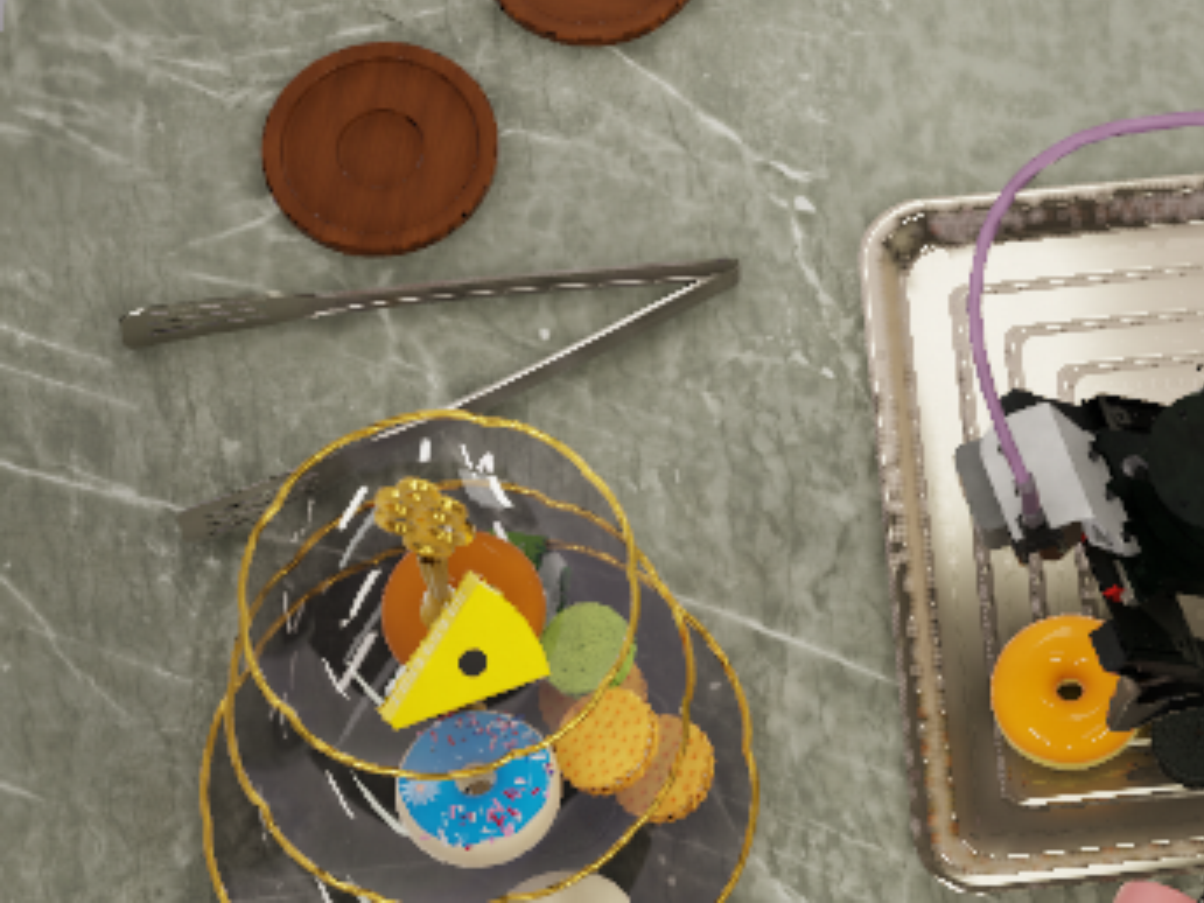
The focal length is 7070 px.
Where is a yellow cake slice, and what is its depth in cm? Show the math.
Location: (463, 652)
Endpoints: (404, 727), (519, 612)
Size in the image = sqrt((519 - 404)^2 + (727 - 612)^2) = 163 px
Real size ≈ 6.5 cm
Distance = focal length * real size / size in the image = 7070 * 6.5 / 163 = 281.9 cm
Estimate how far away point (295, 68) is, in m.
3.289
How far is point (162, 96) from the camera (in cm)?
328.1
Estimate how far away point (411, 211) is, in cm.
325.2
